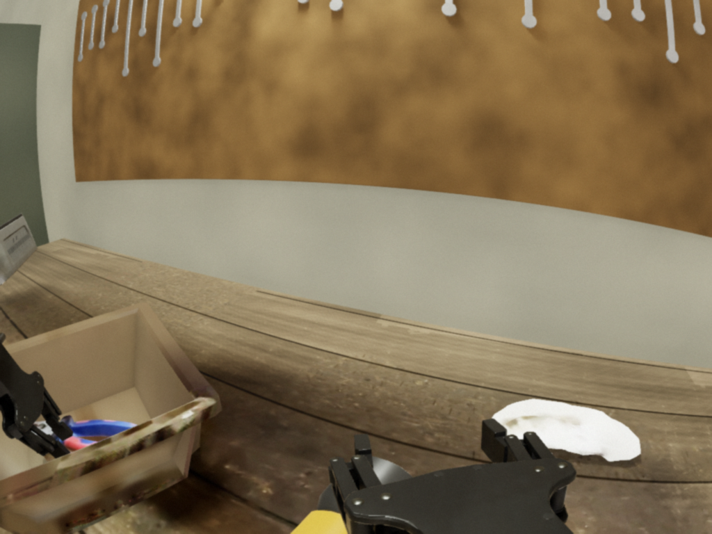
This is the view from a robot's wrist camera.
Say the depth of the surface at (500, 439).
15.8 centimeters
Quick one: depth of the surface at (363, 496)?
11.2 centimeters
From where this photo was taken, how far away is the surface at (94, 355)?
43.9 centimeters
Judging by depth only, is the surface at (15, 446) nearer to the viewer than the surface at (378, 531)?
nope
